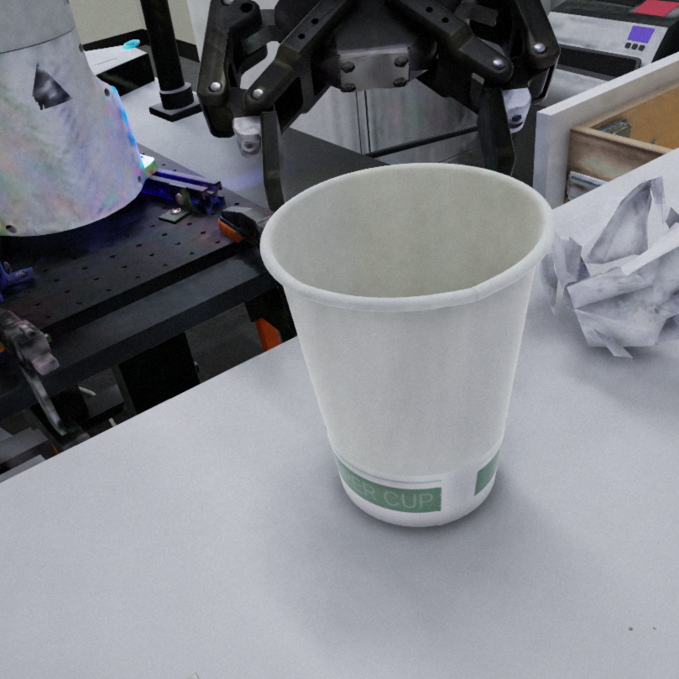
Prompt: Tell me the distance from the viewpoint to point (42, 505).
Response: ~0.281 m.

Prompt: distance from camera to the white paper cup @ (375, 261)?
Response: ~0.267 m.

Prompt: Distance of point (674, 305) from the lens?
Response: ~0.302 m.

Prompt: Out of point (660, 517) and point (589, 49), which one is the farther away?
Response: Point (589, 49).

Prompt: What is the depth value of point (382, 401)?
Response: ~0.212 m.

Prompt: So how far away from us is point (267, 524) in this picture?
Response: ~0.262 m.

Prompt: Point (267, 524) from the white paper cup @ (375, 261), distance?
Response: ~0.107 m.

